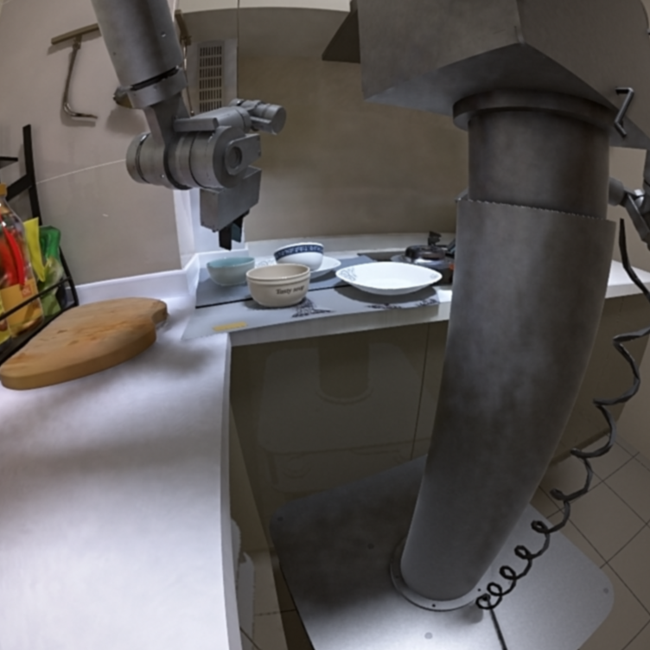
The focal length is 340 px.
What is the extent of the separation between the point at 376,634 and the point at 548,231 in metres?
0.601

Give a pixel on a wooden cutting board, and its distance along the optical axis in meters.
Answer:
[90,340], 0.452 meters

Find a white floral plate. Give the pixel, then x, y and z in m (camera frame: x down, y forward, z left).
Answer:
[393, 283], at (-0.092, 0.729, -0.151)

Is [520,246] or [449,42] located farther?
[520,246]

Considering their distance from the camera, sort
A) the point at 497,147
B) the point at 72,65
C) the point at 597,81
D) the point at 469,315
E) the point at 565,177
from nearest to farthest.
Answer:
the point at 597,81 → the point at 565,177 → the point at 497,147 → the point at 469,315 → the point at 72,65

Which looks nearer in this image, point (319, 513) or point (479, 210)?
point (479, 210)

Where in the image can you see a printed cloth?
[225, 317]

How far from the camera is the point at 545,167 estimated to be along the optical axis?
191mm

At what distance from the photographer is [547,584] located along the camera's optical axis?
39.6cm

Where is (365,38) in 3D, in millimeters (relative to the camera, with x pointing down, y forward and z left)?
(-250, 219, -35)

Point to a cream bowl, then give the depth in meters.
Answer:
(263, 288), 0.598 meters

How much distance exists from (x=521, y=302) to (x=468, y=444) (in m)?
0.153

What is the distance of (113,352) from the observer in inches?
16.53

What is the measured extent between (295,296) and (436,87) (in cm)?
45.7

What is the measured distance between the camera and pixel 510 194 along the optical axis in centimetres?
21.8

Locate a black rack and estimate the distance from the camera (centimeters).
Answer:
(21, 340), 44.2 centimeters

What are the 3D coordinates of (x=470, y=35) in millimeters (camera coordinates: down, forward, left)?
(-163, 128, -82)

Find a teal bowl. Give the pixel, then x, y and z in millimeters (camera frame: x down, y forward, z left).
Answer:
(224, 275), at (-111, 729, 226)

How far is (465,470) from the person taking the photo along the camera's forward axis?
0.309 m

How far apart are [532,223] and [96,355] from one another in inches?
20.82

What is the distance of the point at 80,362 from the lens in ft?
1.271

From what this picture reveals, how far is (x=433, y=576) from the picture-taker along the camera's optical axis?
393 mm

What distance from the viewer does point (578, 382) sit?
0.247 metres
